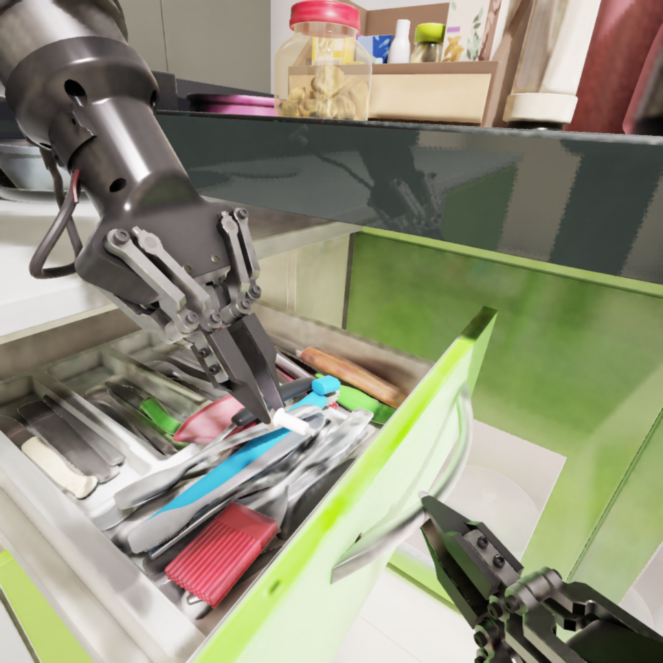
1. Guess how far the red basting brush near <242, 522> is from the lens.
25.6cm
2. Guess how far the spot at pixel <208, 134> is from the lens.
35.8cm
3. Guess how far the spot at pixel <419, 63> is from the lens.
50.5cm
